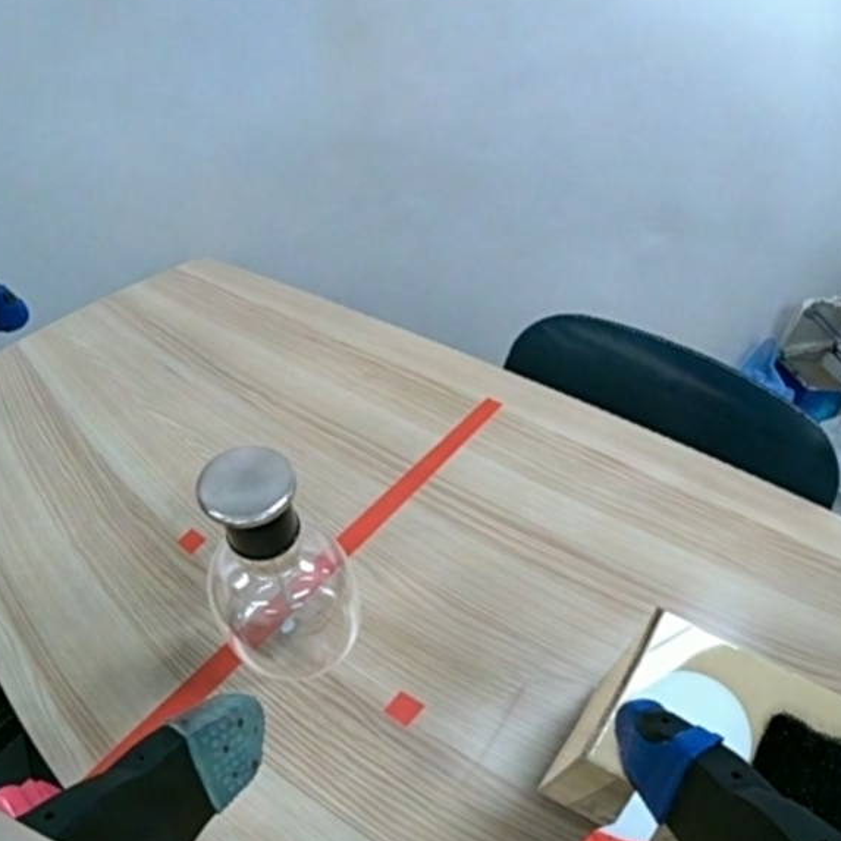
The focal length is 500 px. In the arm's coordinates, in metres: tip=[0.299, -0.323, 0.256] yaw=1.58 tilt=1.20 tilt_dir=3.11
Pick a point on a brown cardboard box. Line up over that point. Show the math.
Brown cardboard box: at (758, 683)
Going straight down, the gripper lands at: (421, 801)
Offset right in the picture ≈ 0.168 m
Offset up in the picture ≈ 0.032 m
Picture right, in the arm's axes = (cos(yaw), sin(yaw)) = (cos(1.58), sin(1.58)) = (-0.009, 1.000)
Picture up, in the arm's axes = (-sin(yaw), cos(yaw)) = (-1.000, -0.009)
Move = offset right × picture right + offset up × picture up = 0.168 × (-0.009, 1.000) + 0.032 × (-1.000, -0.009) = (-0.034, 0.168) m
New position = tip + move = (0.299, -0.323) + (-0.034, 0.168) = (0.265, -0.155) m
Length of the move = √((-0.034)² + 0.168²) = 0.171 m
Lined up already (within 0.02 m)? 0.171 ≥ 0.02, so no
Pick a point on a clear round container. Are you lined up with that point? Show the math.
Clear round container: at (306, 623)
Going straight down, the gripper lands at: (421, 801)
Offset right in the picture ≈ -0.068 m
Offset up in the picture ≈ 0.079 m
Picture right, in the arm's axes = (cos(yaw), sin(yaw)) = (cos(1.58), sin(1.58)) = (-0.009, 1.000)
Picture up, in the arm's axes = (-sin(yaw), cos(yaw)) = (-1.000, -0.009)
Move = offset right × picture right + offset up × picture up = -0.068 × (-0.009, 1.000) + 0.079 × (-1.000, -0.009) = (-0.078, -0.069) m
New position = tip + move = (0.299, -0.323) + (-0.078, -0.069) = (0.221, -0.392) m
Length of the move = √((-0.078)² + (-0.069)²) = 0.104 m
Lined up (within 0.02 m)? 0.104 ≥ 0.02, so no
